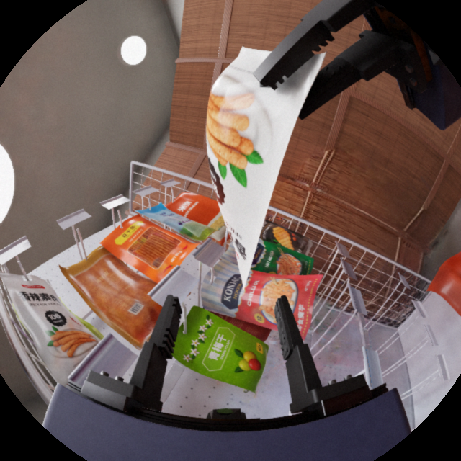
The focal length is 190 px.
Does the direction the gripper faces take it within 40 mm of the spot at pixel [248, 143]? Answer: no
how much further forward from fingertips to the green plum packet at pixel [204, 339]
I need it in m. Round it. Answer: around 0.10 m
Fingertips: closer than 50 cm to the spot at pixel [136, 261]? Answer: yes
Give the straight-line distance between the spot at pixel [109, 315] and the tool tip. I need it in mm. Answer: around 292 mm
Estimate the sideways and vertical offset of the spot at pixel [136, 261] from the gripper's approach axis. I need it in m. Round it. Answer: 0.22 m left and 0.15 m down
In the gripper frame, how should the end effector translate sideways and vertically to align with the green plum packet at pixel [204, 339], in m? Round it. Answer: 0.05 m left and 0.23 m down
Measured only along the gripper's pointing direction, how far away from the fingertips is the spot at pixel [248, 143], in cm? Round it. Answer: around 3 cm
